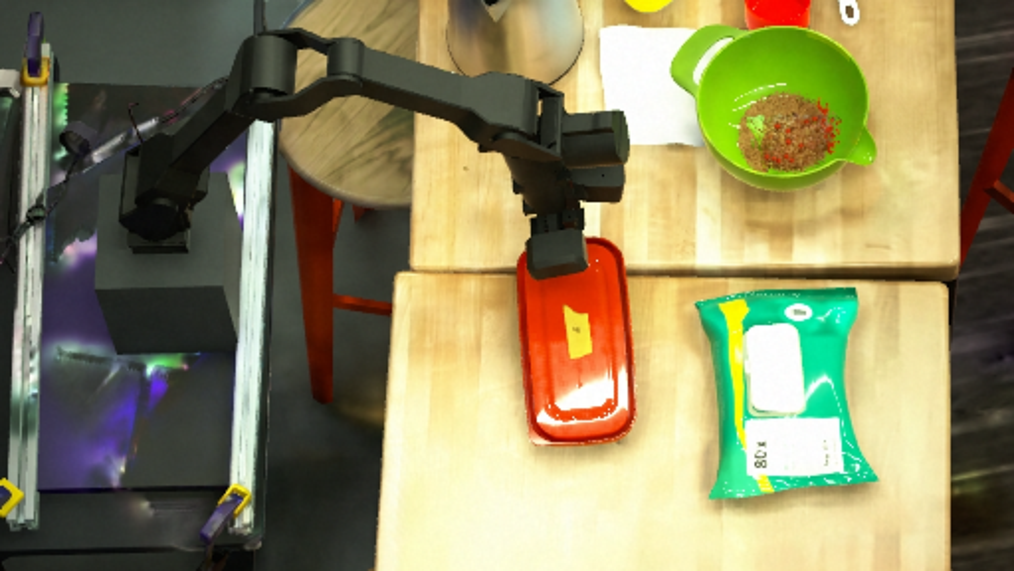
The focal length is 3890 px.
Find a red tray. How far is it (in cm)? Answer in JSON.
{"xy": [587, 308], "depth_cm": 413.0}
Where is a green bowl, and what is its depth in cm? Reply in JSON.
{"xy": [826, 78], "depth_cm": 423.9}
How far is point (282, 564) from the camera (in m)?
5.099
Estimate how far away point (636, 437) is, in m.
4.100
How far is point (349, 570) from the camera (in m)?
5.089
